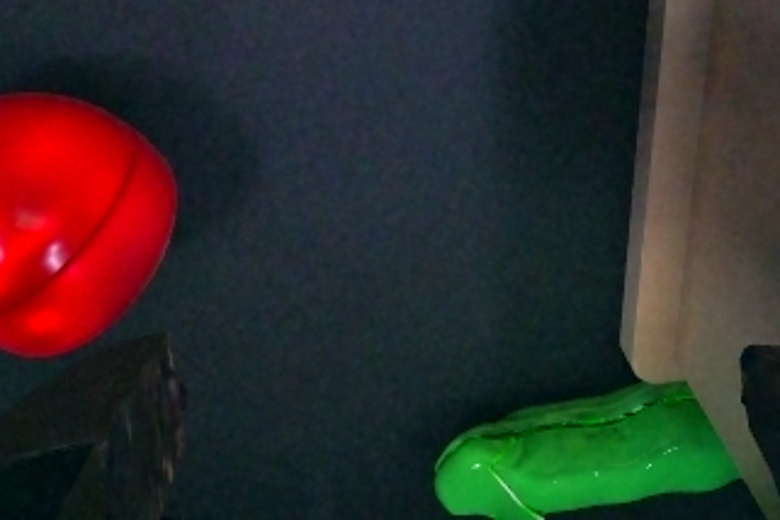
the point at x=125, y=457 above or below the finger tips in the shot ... below
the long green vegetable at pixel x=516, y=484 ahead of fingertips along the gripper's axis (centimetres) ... 12.0
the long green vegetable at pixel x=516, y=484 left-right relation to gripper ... right
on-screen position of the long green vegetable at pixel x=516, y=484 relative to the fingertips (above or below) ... below
